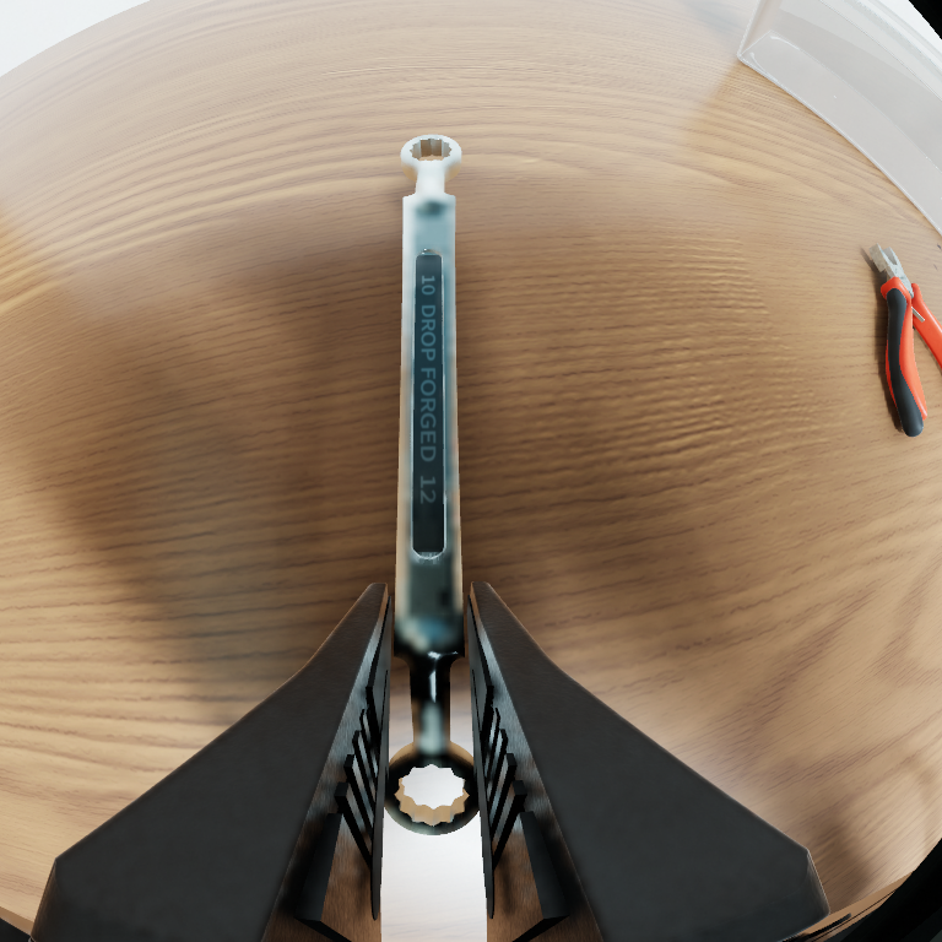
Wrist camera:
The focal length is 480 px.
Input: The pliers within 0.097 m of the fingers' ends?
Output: No.
